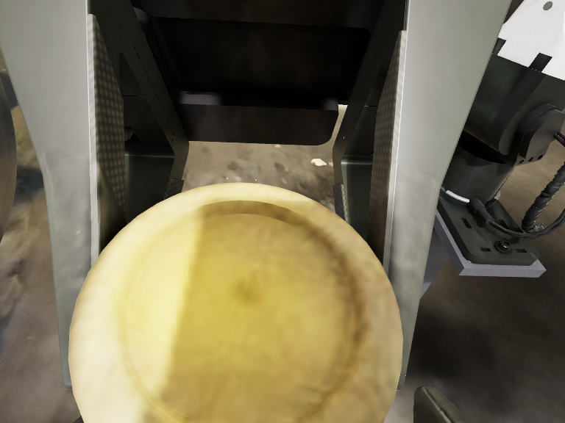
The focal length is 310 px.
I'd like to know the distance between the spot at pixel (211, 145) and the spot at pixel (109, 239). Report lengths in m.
1.139 m
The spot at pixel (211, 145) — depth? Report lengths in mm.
1139 mm
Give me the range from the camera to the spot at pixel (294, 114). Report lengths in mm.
99 mm
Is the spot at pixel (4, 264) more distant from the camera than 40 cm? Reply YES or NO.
YES
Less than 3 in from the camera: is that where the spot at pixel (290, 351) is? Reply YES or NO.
YES
